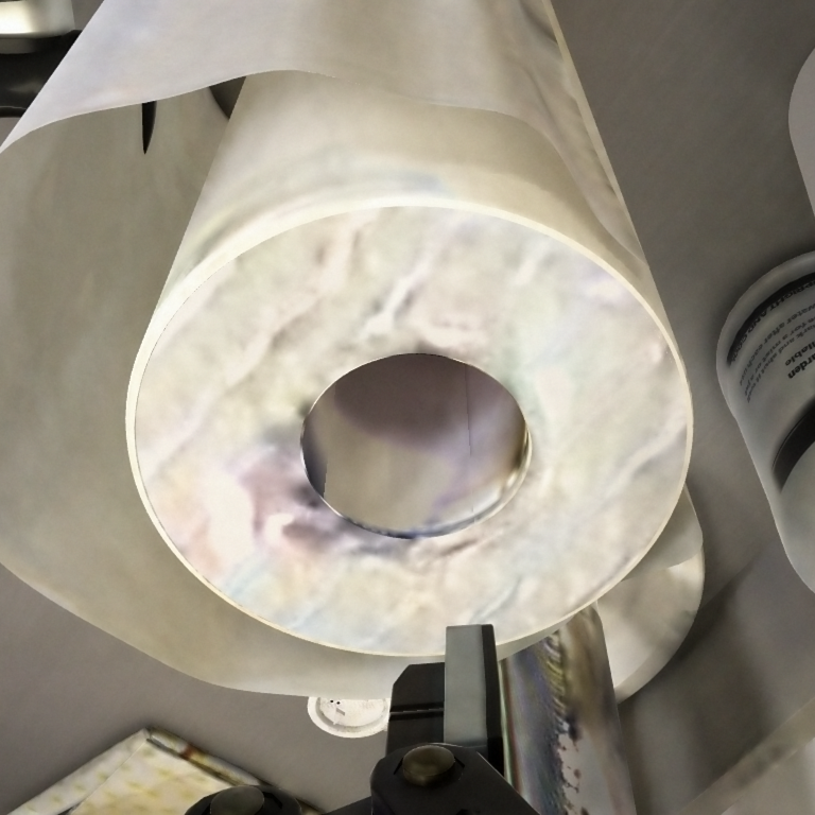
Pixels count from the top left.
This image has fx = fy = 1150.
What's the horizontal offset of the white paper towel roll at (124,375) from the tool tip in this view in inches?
left 4.7
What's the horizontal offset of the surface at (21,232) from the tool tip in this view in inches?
left 4.9
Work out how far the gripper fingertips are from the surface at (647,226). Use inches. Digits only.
13.8
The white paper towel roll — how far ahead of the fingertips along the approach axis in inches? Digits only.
5.6
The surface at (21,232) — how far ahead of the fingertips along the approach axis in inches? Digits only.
3.7
